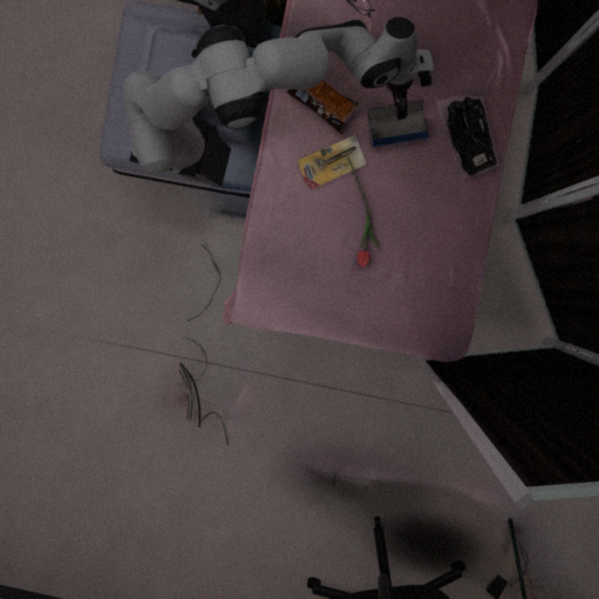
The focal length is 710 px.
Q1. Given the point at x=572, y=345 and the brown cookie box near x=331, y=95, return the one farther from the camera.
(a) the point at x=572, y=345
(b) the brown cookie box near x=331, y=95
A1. a

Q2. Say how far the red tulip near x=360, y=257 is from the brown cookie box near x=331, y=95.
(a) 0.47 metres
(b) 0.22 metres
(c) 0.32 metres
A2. a

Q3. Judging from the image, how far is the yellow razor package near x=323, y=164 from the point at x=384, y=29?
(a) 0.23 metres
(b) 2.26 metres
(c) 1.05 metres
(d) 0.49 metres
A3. d

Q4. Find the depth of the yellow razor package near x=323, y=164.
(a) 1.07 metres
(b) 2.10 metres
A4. b

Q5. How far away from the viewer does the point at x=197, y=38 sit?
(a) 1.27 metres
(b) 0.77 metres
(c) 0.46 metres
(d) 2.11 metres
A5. d

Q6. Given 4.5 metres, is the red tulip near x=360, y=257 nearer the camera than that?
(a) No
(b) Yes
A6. b

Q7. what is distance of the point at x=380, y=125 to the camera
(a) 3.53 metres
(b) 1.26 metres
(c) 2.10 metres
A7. c

